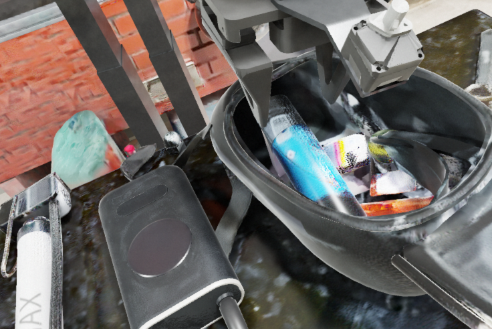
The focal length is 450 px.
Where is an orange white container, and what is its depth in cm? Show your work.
Position in the image: (392, 182)
Endpoints: (370, 185), (414, 179)
Span in the image = √((414 − 370)² + (185 − 179)²) = 44 px
Physical span ≈ 3.4 cm
Depth = focal length × physical span ÷ span in the image = 450 × 3.4 ÷ 44 = 34.8 cm
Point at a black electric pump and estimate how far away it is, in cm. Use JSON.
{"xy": [143, 236], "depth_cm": 34.6}
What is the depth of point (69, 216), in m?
0.430
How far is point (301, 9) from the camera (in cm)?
22.5
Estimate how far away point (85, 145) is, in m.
1.343
